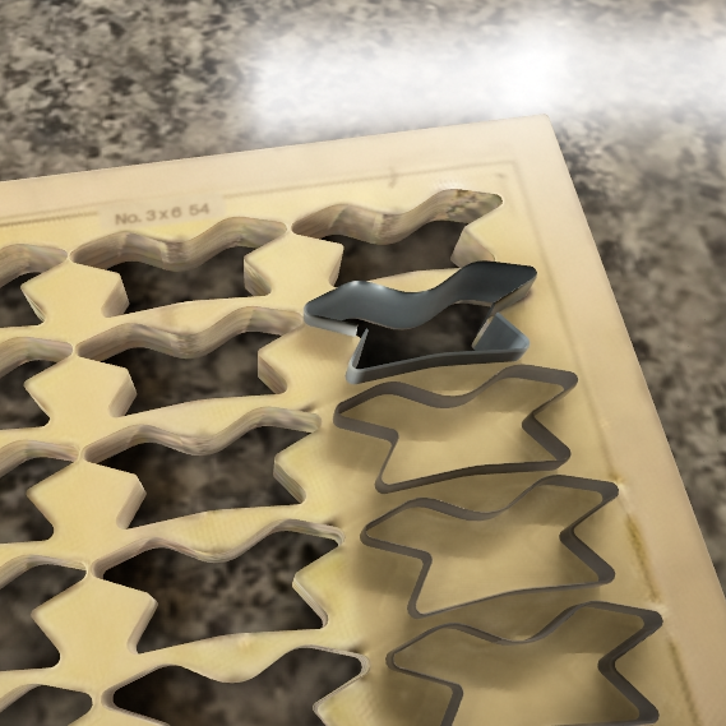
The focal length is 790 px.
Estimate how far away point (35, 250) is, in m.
0.22
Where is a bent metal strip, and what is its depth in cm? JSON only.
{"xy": [496, 336], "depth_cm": 21.2}
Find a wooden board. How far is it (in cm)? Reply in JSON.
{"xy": [466, 615], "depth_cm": 18.3}
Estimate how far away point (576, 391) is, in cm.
20.4
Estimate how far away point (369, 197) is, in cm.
22.7
